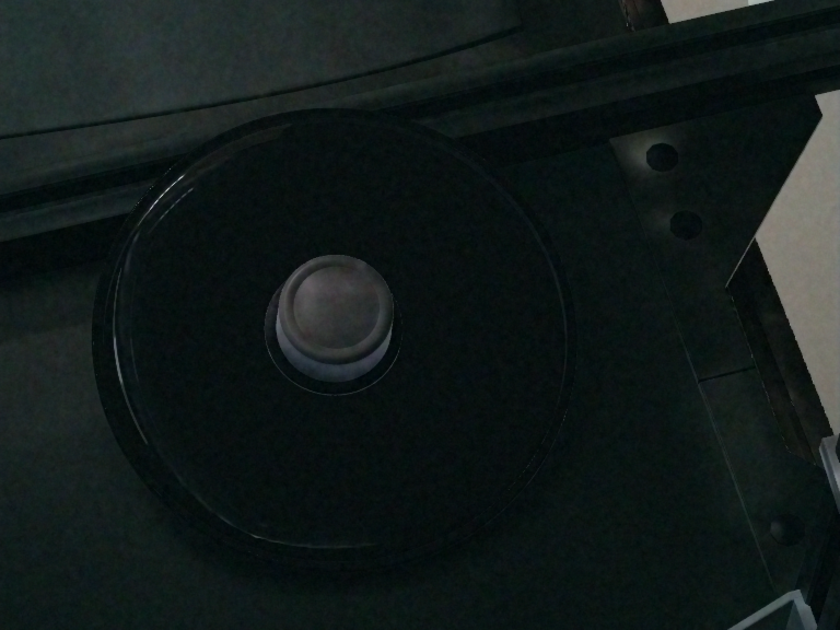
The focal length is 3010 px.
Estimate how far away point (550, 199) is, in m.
0.77
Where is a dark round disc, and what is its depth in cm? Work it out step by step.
Pixel: (328, 384)
Endpoints: (91, 341), (577, 341)
Size in the image = 577 − 91 = 486 px
Physical size ≈ 11.8 cm
Distance from the camera = focal length × physical size / size in the image = 3010 × 11.8 / 486 = 73.1 cm
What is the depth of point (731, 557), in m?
0.72
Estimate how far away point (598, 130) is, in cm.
77.5
